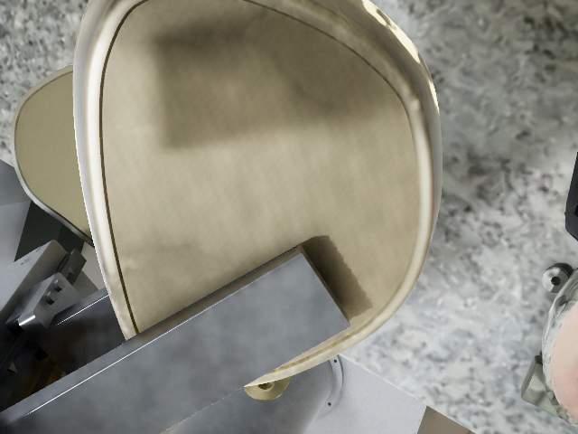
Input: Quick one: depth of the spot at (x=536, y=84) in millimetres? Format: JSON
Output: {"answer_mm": 269}
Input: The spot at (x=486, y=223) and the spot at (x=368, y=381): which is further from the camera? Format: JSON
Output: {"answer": "spot at (x=368, y=381)"}
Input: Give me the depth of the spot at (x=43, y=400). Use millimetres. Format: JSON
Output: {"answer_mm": 141}
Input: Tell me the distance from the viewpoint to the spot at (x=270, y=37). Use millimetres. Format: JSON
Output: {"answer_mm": 120}
